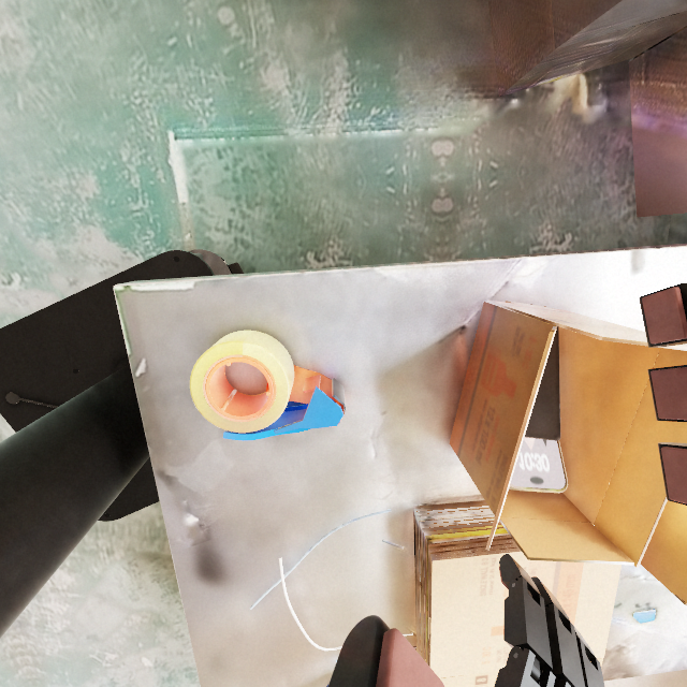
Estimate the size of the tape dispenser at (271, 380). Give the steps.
Real span ≈ 15.4 cm
Opposite edges: (191, 394), (320, 373)
Span in pixels = √((320 − 191)² + (394 − 373)²) = 131 px
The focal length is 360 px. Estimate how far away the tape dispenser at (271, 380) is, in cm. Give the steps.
Distance from the camera = focal length × real span ÷ span in pixels = 360 × 15.4 ÷ 131 = 42.3 cm
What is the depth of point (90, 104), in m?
1.021
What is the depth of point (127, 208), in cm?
109.1
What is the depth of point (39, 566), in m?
0.391
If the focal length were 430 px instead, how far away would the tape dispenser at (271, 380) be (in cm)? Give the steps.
Distance from the camera = focal length × real span ÷ span in pixels = 430 × 15.4 ÷ 131 = 50.5 cm
